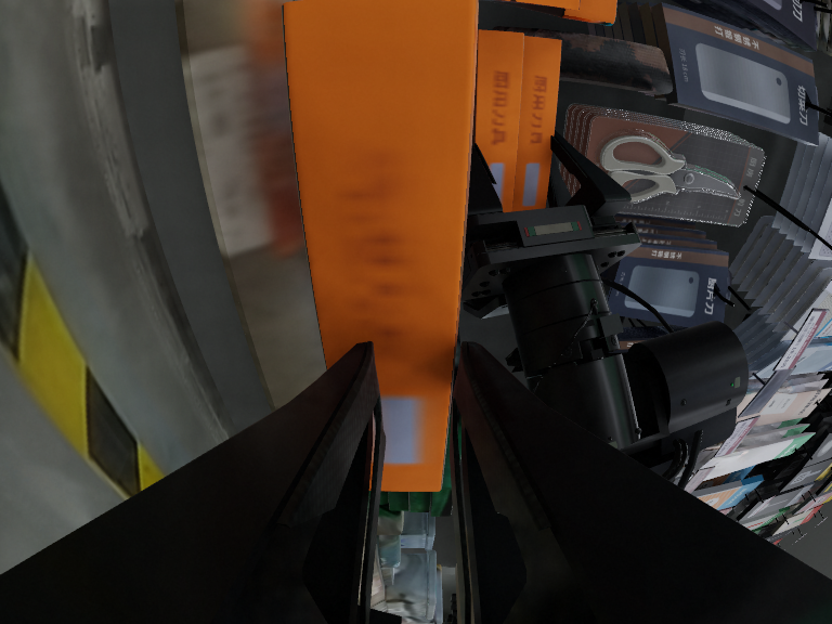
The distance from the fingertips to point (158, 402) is 24.2 cm.
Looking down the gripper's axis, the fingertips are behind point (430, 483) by 0.7 cm.
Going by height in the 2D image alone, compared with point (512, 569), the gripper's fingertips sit higher.
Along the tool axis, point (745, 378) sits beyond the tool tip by 7.2 cm.
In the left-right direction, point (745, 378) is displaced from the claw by 18.7 cm right.
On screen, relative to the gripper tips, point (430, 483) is lower.
